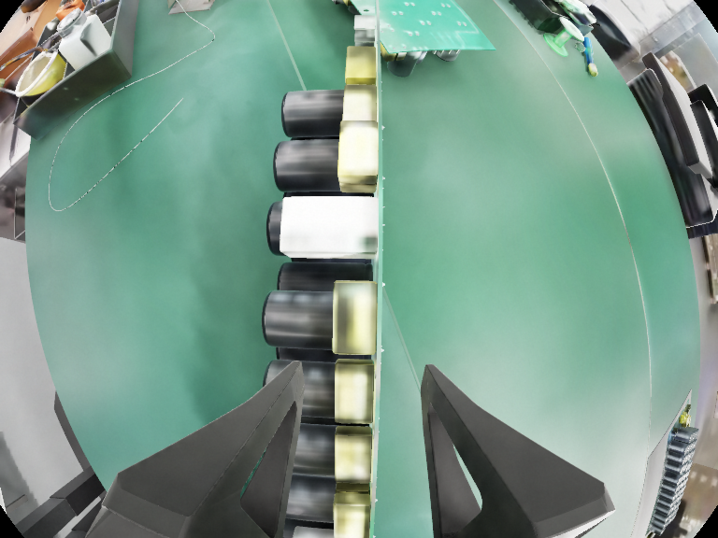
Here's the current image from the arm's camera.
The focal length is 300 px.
[INFO] range to the spool @ column 557, row 46: 41 cm
[INFO] viewer distance to the surface at column 308, row 422: 18 cm
[INFO] distance camera to the surface at column 391, row 266: 31 cm
[INFO] the surface at column 402, row 336 compared to the surface at column 313, row 207, nearer: the surface at column 313, row 207
[INFO] line length the spool @ column 557, row 46 to the surface at column 308, row 422: 79 cm
[INFO] camera range to the surface at column 664, row 330: 39 cm
